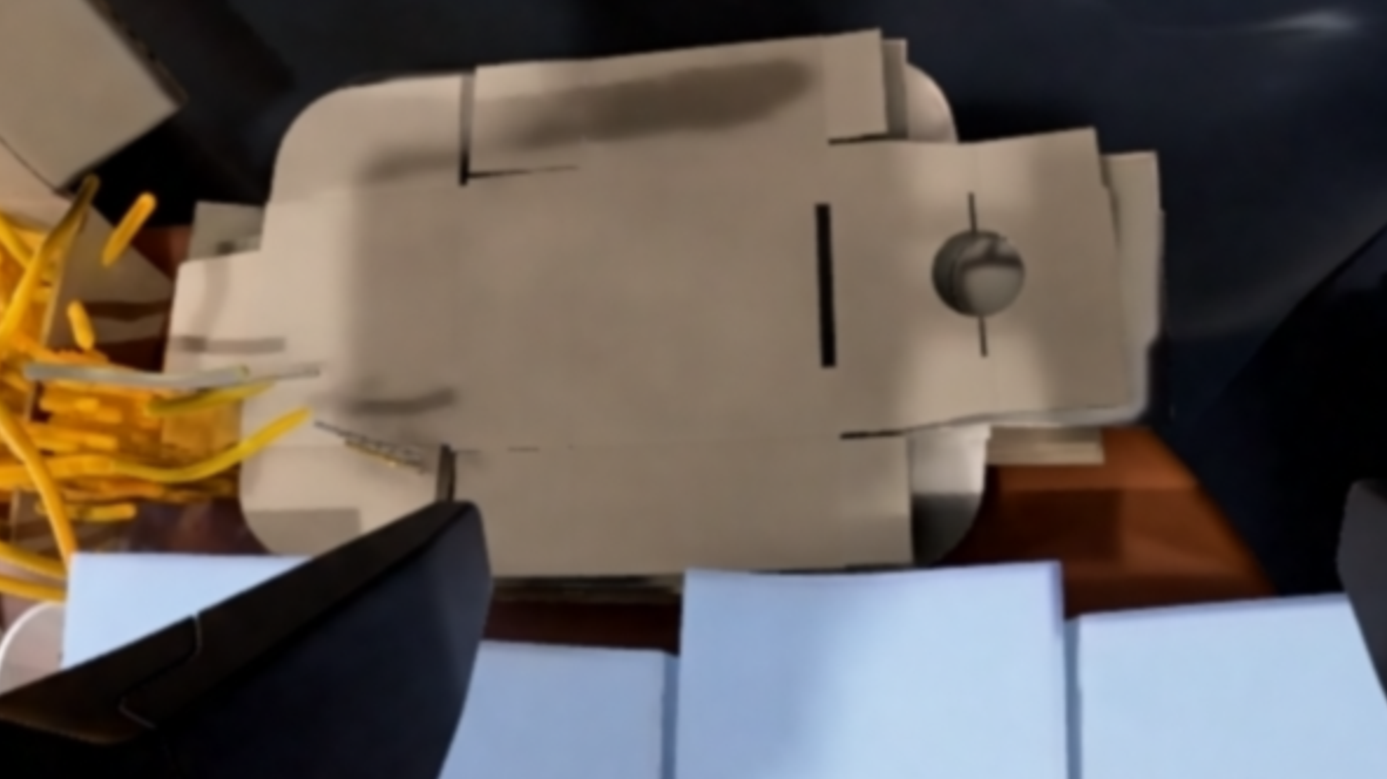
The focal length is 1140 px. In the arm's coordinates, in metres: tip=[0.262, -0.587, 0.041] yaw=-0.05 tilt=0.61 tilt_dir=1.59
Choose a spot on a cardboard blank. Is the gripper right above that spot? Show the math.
Cardboard blank: at (714, 444)
Spot straight below the gripper: (915, 602)
Error right in the picture ≈ -0.045 m
Error up in the picture ≈ 0.039 m
Picture right, in the arm's axes = (cos(yaw), sin(yaw)) = (cos(-0.05), sin(-0.05)) = (0.999, -0.050)
Picture up, in the arm's axes = (-sin(yaw), cos(yaw)) = (0.050, 0.999)
Move = error right * picture right + error up * picture up = -0.045 * (0.999, -0.050) + 0.039 * (0.050, 0.999) = (-0.043, 0.041) m
New position = tip + move = (0.262, -0.587) + (-0.043, 0.041) = (0.219, -0.546) m
Distance to move = sqrt((-0.043)^2 + 0.041^2) = 0.059 m
Lined up (within 0.02 m)? 0.059 >= 0.02, so no
